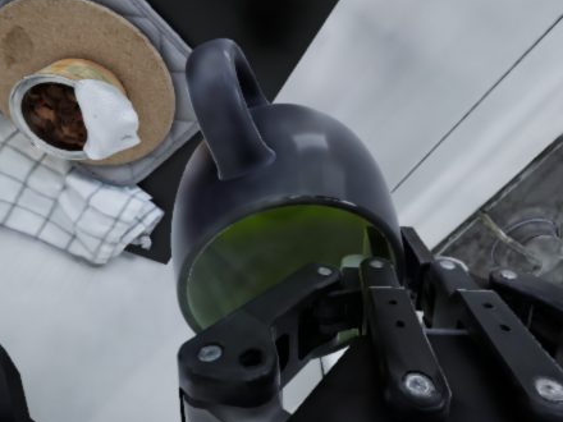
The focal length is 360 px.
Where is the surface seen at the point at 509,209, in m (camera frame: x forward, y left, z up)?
(0.372, -0.257, 0.002)

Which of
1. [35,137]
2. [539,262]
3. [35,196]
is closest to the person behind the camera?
[539,262]

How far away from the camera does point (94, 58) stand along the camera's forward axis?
14.89 inches

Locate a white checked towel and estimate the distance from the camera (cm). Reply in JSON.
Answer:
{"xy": [4, 186], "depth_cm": 47.2}

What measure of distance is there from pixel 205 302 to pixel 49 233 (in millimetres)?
435

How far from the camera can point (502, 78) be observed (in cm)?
28.7

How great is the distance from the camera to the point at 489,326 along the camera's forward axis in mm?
83

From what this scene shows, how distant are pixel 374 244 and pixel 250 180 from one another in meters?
0.058

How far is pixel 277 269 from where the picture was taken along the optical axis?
0.719 ft

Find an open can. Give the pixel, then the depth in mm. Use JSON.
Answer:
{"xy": [105, 99], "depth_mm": 343}

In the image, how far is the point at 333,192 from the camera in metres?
0.119

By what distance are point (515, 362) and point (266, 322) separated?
57 mm

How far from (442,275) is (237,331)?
0.223 feet

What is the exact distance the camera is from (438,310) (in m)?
0.111

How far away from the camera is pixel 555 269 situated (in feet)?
1.444

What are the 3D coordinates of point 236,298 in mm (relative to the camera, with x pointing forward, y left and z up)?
(189, 22, -45)

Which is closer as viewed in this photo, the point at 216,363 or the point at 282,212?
the point at 216,363

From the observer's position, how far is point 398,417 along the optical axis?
0.065m
